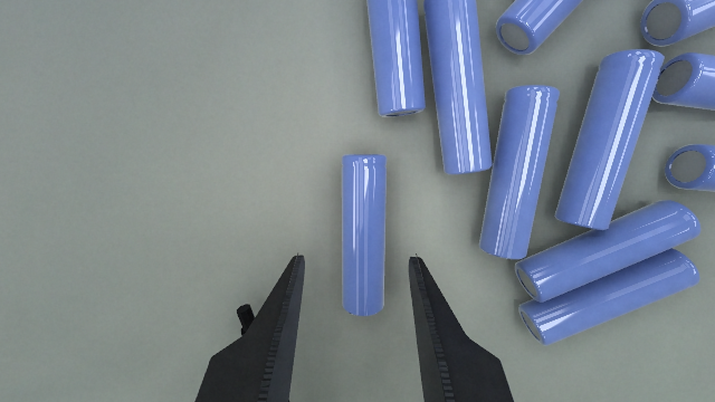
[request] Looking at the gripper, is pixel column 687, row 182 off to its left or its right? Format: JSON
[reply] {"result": "right"}
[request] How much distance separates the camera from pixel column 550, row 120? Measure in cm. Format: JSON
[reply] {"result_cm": 10.5}
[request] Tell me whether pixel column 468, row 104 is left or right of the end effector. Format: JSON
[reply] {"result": "right"}
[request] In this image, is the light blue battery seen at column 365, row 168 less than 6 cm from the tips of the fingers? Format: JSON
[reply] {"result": true}
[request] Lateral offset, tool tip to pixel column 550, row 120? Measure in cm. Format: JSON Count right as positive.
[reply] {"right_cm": 7.0}
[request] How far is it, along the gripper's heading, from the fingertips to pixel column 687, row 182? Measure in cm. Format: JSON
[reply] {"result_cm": 3.3}
